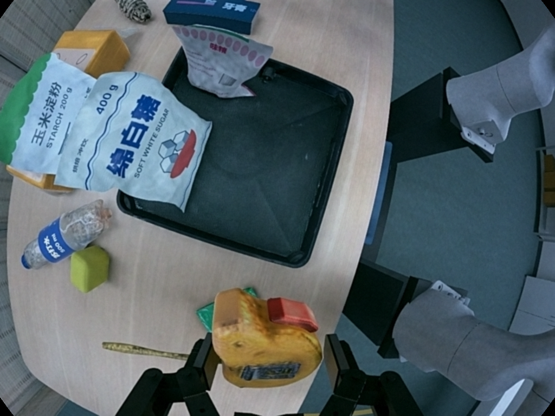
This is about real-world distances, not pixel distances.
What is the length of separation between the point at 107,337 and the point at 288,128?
0.471m

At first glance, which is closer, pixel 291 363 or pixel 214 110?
pixel 291 363

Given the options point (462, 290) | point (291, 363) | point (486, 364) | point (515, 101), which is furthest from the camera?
point (462, 290)

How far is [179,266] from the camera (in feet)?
1.019

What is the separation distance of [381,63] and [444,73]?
0.693 ft

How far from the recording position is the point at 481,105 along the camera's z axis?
1.006 ft

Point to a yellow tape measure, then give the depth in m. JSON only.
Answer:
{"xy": [279, 359], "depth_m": 0.114}

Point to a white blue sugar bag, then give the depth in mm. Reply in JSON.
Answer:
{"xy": [158, 160], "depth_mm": 225}

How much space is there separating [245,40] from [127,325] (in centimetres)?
43.6

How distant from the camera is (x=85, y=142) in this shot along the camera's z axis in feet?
0.491

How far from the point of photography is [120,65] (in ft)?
0.889

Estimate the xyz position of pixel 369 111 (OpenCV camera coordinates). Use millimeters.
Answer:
(160, -168, 359)

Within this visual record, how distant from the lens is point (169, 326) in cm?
30.7

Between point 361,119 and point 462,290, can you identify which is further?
point 462,290

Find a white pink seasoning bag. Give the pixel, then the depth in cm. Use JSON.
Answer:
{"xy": [223, 60], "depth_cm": 23.2}

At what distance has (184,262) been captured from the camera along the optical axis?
12.28 inches

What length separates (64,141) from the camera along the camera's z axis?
194mm

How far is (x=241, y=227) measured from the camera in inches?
12.61

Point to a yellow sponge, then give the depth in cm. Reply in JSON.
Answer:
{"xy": [84, 261], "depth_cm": 22.5}

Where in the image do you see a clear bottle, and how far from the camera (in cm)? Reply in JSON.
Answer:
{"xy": [90, 218], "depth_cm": 23.8}

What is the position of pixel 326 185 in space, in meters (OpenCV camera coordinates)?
(0.068, -0.031, 0.315)

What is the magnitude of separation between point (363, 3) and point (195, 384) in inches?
26.31
